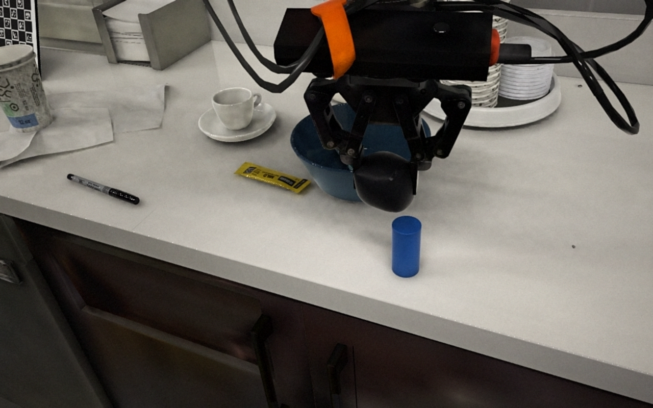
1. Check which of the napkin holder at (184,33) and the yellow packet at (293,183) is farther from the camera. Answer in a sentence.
The napkin holder is farther.
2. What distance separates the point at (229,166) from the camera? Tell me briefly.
Close to 767 millimeters.
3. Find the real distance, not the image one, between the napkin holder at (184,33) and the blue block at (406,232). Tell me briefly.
roughly 773 millimeters
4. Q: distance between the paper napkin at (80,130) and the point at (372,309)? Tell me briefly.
Just about 595 millimeters.
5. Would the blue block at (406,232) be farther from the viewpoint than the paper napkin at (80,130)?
No
